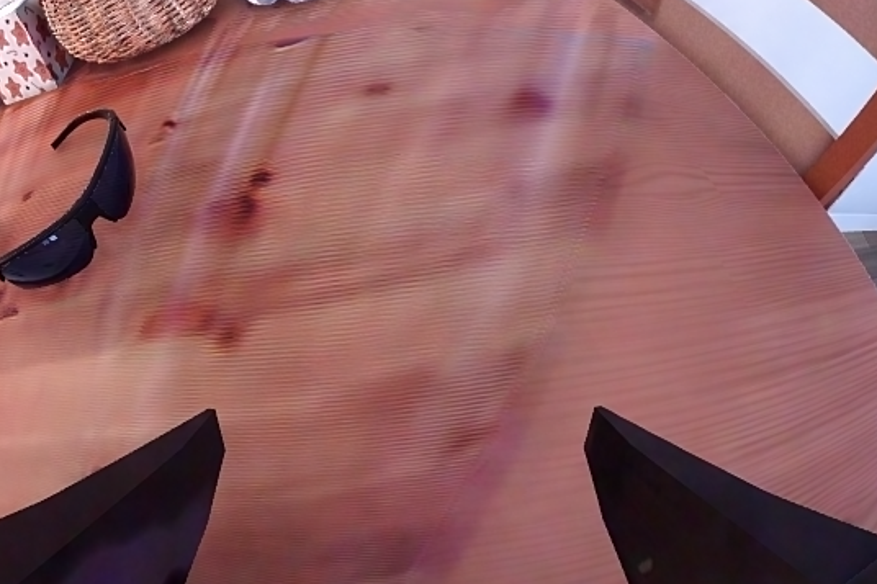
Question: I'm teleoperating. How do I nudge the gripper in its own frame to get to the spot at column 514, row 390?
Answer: Right by 5.4 centimetres, then down by 6.0 centimetres, then forward by 10.7 centimetres.

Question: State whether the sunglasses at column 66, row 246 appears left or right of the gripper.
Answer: Left.

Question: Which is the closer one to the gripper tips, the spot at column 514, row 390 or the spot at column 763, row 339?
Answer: The spot at column 514, row 390.

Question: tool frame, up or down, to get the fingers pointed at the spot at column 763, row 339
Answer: Down.

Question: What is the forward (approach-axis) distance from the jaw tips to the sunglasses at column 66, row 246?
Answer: 14.6 centimetres.

